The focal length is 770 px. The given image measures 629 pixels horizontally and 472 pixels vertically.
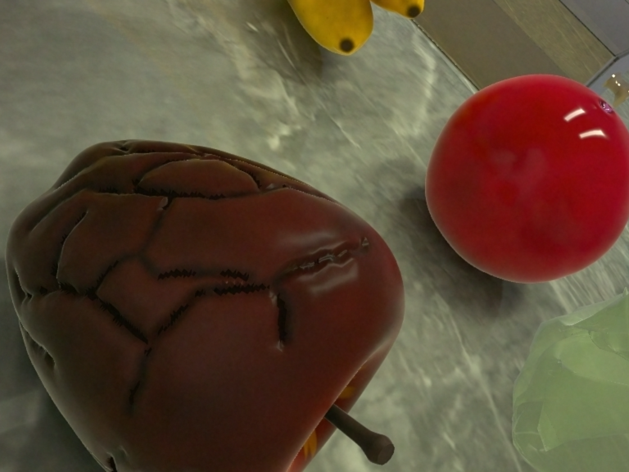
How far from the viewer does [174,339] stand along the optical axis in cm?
11.1

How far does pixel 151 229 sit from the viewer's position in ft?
0.39

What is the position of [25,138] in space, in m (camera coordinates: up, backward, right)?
(0.024, -0.189, -0.070)

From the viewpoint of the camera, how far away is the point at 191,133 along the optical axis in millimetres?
230

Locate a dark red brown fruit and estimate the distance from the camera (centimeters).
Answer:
(156, 274), 11.5 centimeters

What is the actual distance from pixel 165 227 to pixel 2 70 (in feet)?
0.35

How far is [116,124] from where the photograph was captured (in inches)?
8.37

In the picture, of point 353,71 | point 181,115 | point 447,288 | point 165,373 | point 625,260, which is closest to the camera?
point 165,373

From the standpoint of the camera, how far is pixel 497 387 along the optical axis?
240 millimetres

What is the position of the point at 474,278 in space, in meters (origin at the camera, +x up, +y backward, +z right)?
(-0.015, -0.275, 0.057)

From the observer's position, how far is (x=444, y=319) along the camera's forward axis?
0.25 meters

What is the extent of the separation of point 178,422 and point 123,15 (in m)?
0.17

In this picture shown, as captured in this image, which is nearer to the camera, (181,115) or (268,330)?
(268,330)

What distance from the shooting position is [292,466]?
0.14 metres

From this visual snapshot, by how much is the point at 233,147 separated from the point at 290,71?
0.07m

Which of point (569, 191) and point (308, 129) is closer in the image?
point (569, 191)

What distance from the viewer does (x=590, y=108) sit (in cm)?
24.5

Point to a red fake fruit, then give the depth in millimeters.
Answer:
(567,192), 236 millimeters

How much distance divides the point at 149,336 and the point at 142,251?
0.042 feet
